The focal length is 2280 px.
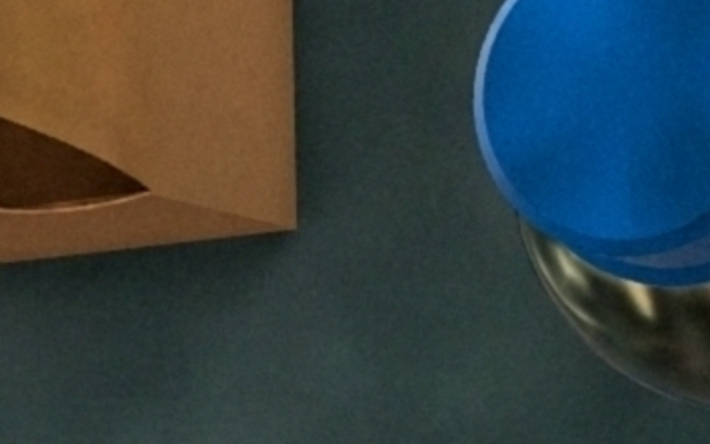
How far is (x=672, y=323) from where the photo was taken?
241 mm

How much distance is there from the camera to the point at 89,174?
1.338 feet

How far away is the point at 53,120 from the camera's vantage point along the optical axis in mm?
334

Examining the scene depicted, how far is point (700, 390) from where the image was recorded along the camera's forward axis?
255 mm

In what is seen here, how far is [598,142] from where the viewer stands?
20.8 centimetres

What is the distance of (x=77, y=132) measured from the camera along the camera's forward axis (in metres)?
0.34

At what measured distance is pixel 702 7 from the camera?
206 mm

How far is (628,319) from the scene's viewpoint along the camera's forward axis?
0.24 m

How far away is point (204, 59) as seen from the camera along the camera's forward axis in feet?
1.20

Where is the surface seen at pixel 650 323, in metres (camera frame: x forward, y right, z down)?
(0.243, 0.032, 0.011)

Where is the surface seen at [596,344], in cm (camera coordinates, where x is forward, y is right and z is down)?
(26.1, 2.8, 1.4)

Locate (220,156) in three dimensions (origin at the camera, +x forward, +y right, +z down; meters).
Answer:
(0.369, -0.022, -0.011)
